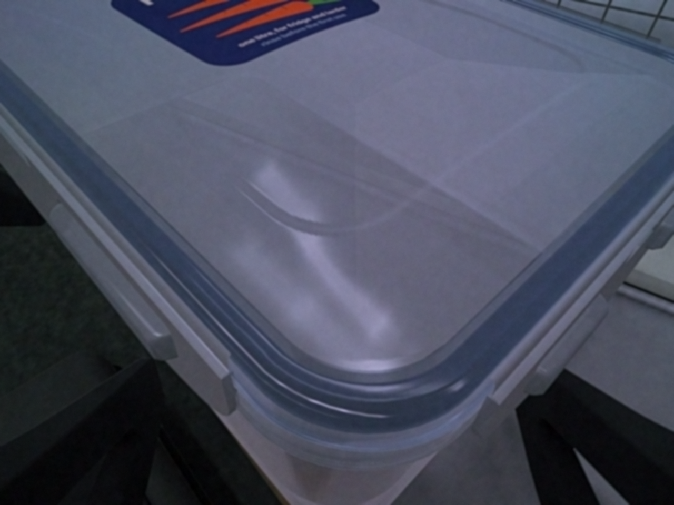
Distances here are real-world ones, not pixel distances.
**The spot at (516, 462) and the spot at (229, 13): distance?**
15.5 centimetres

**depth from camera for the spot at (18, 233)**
Roughly 105.3 centimetres from the viewpoint.

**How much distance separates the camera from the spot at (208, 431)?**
Maybe 78.2 centimetres.

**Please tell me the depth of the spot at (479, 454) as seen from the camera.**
Close to 16.1 centimetres.

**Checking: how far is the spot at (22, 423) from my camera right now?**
The spot at (22, 423) sits about 60.2 centimetres away.

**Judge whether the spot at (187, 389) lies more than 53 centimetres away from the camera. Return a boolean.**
true

